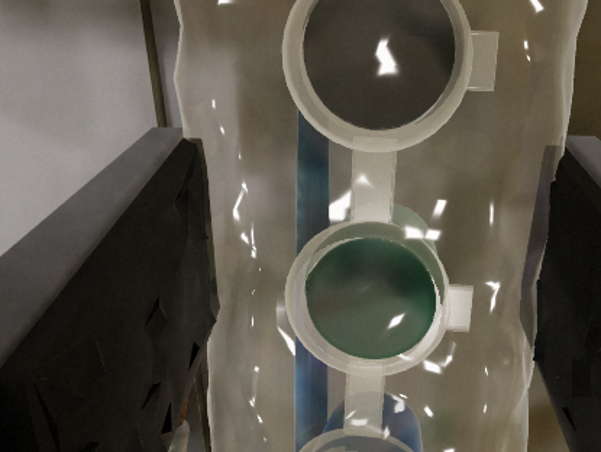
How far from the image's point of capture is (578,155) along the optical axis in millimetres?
66

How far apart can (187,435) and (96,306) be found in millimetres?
88

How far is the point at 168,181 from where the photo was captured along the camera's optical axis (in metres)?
0.06

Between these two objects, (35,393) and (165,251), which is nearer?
(35,393)

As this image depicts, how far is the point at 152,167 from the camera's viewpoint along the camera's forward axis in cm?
6.5

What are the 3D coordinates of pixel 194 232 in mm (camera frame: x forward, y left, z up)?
(72, 11, -1)

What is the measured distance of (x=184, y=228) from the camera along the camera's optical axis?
6.7cm

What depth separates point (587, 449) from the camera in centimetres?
5.5

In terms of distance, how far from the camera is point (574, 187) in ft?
0.20

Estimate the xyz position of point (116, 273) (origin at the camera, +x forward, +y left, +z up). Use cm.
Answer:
(4.9, 1.4, -0.4)

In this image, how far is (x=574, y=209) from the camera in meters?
0.06

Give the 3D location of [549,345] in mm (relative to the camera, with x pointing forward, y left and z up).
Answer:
(67, -27, -13)

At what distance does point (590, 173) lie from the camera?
63mm

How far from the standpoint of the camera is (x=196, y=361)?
0.07 meters

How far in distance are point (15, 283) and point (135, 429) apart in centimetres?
1.6

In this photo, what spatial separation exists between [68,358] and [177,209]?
0.084 feet
